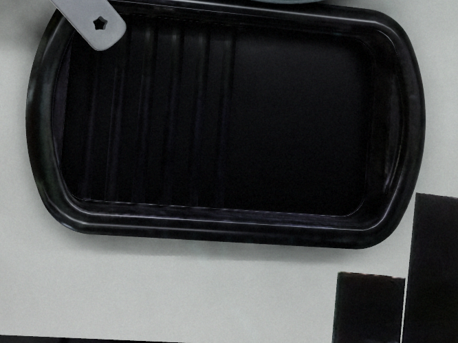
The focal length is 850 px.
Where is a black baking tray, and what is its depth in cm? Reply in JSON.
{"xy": [313, 84], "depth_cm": 57.1}
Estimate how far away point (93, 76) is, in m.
0.539
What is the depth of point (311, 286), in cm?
56.7
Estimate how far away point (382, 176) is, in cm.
56.1
